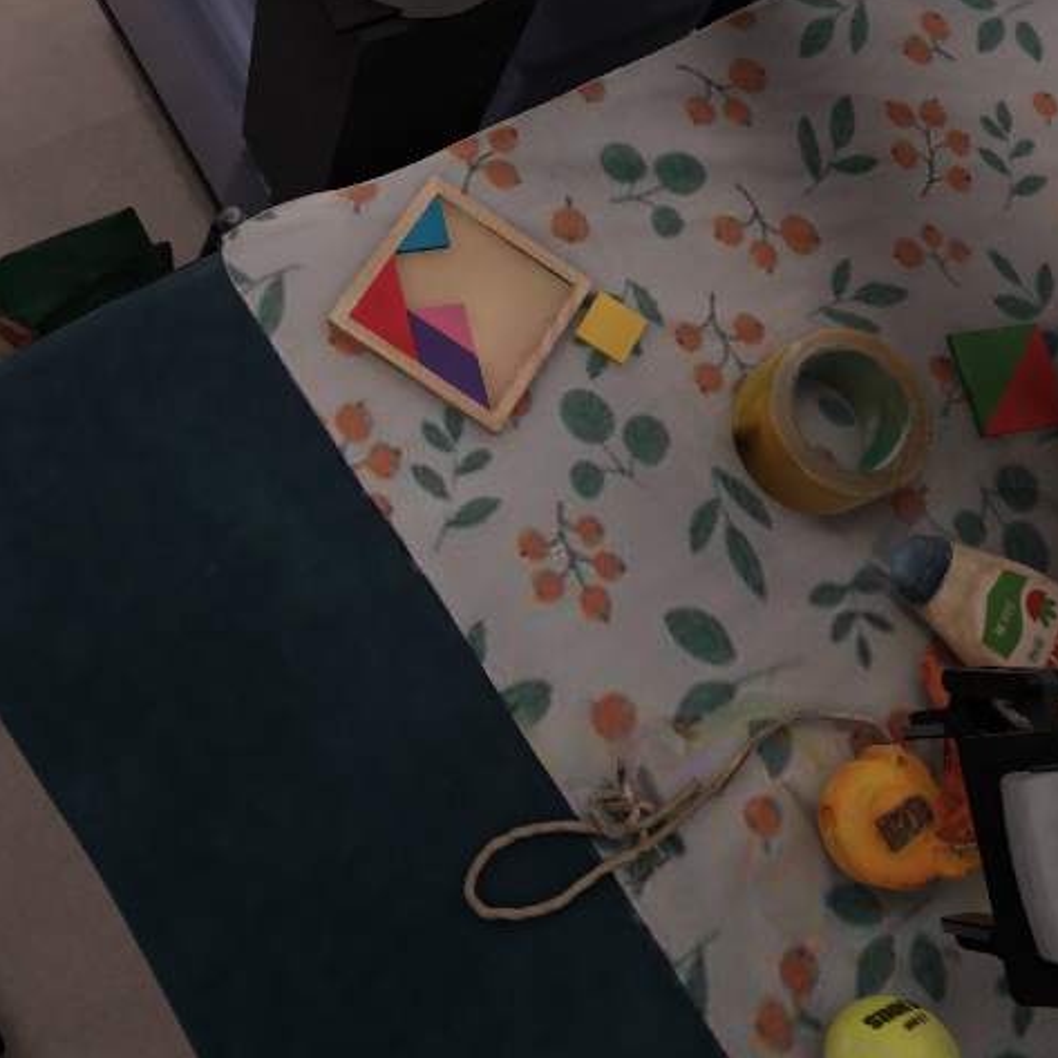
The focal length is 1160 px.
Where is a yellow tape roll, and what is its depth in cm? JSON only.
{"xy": [893, 392], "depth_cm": 70.0}
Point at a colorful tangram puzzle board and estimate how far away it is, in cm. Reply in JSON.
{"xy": [535, 294], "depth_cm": 71.5}
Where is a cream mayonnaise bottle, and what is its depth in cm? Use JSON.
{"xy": [985, 602], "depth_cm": 67.4}
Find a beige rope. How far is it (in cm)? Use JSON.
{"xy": [600, 871], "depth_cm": 61.8}
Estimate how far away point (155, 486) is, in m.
0.636
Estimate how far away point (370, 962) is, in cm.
58.7
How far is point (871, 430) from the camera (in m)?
0.726
